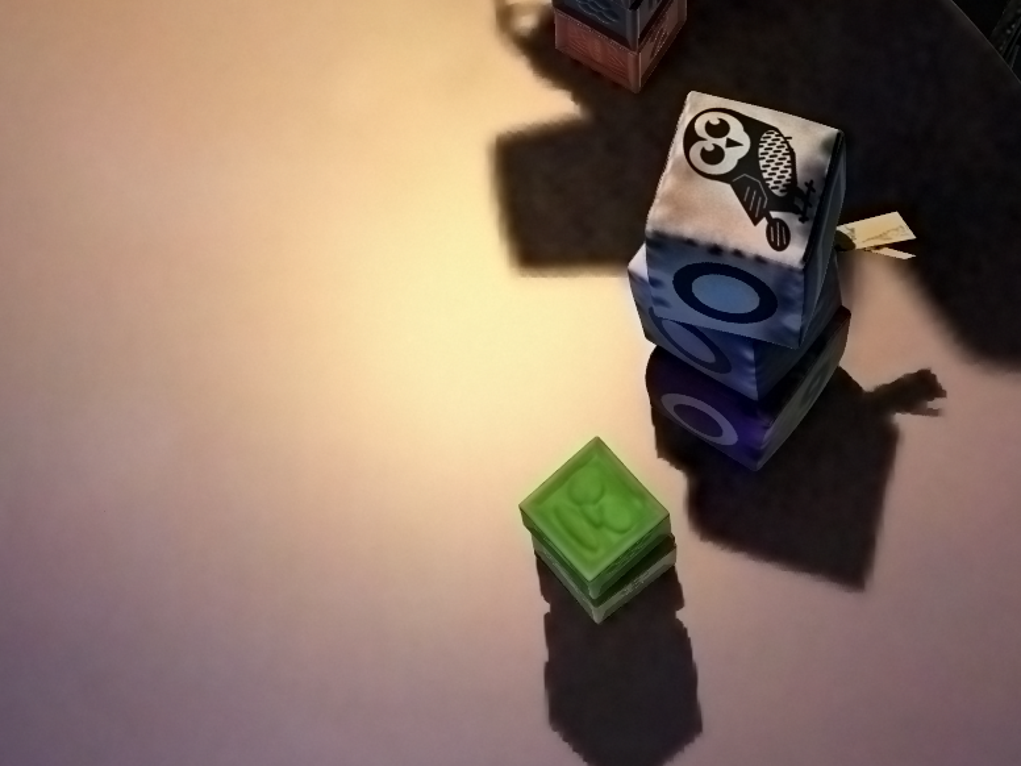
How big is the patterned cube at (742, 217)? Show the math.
True span ≈ 11.4 cm
Opposite edges: (716, 328), (768, 109)
Apparent span = sqrt((768 - 716)^2 + (328 - 109)^2) = 225 px
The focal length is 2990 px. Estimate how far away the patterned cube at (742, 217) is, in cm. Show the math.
Depth = focal length * true span / apparent span = 2990 * 11.4 / 225 = 151.5 cm
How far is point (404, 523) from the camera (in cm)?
162.7
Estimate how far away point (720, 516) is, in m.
1.631
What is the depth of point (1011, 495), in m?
1.637
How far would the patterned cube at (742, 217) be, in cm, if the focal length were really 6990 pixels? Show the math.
Depth = focal length * true span / apparent span = 6990 * 11.4 / 225 = 354.2 cm
